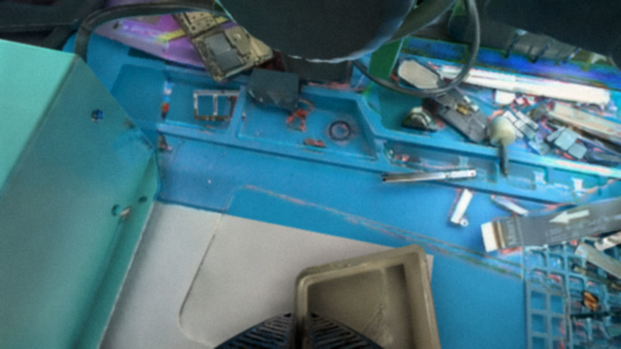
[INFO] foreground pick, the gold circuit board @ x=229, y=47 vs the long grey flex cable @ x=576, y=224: The long grey flex cable.
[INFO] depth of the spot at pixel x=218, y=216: 7.2in.
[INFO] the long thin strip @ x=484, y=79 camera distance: 8.2in.
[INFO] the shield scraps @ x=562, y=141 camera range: 7.5in.
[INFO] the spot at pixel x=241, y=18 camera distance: 3.2in.
